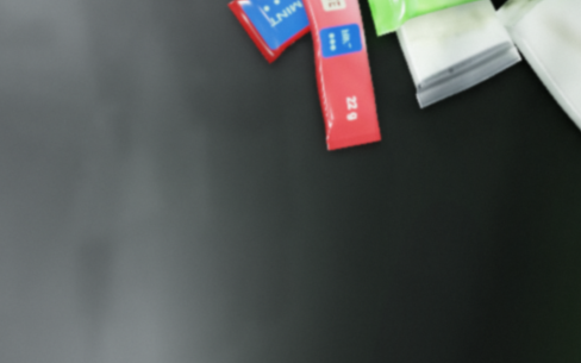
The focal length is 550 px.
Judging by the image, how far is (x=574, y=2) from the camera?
40.0 centimetres

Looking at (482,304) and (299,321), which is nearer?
(299,321)

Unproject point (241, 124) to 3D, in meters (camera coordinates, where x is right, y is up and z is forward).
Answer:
(-0.033, 0.038, 0.366)

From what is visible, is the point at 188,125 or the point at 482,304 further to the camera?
the point at 482,304

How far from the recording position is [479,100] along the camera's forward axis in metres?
0.40

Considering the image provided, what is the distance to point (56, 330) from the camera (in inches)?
13.28

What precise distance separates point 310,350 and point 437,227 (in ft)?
0.40

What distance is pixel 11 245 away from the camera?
334mm

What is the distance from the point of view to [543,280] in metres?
0.41

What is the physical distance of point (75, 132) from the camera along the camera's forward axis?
345 mm

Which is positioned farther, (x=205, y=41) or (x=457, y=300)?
(x=457, y=300)

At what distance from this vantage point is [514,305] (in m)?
0.40

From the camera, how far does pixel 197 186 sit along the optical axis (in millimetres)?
359

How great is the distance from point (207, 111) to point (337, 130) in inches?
3.46

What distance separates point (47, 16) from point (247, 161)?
0.16 m

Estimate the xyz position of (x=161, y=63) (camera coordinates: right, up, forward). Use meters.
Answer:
(-0.084, 0.077, 0.358)

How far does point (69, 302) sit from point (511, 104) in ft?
1.09
